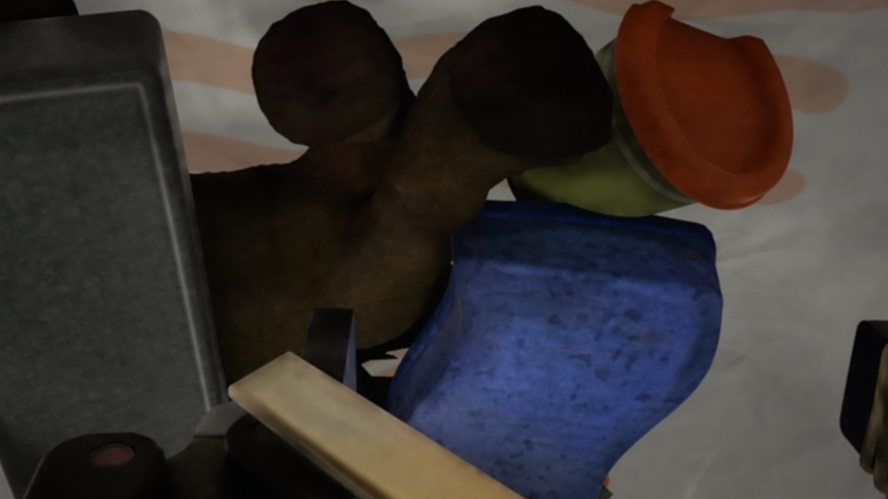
| hand-cam up/down offset from the gripper's centerline to the spot at pixel (463, 456) | down by 73 millimeters |
| measured fingertip distance to the spot at pixel (89, 206) | 96 millimeters |
| sideways move to the spot at pixel (463, 456) | left by 18 millimeters |
| the spot at pixel (463, 456) forward distance from tips along the gripper's axis | 74 millimeters |
